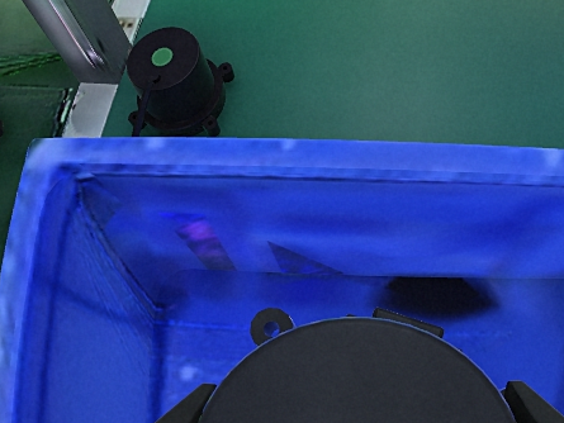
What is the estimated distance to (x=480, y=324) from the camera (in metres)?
0.36

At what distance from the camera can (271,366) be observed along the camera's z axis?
92 mm

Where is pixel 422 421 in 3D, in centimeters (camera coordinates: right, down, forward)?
(2.1, 3.3, 8.5)

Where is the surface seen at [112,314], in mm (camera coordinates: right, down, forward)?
(-99, 59, 326)

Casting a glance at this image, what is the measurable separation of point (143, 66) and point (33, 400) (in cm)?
24.2

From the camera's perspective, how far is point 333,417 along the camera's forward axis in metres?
0.09

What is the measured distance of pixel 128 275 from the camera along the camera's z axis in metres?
0.35

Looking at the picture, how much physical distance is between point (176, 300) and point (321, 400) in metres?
0.32

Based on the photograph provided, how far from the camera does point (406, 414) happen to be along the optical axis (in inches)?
3.38

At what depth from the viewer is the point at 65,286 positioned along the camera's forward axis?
274 millimetres

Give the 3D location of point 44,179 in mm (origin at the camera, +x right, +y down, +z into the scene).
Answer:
(-110, -14, 255)

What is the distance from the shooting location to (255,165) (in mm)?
243

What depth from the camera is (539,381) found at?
34.2cm

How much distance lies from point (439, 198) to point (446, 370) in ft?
0.57

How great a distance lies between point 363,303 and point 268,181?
0.511 ft

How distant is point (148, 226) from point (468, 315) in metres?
0.21

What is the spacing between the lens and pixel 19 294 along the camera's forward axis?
0.24 m

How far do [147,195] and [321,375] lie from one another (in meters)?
0.20
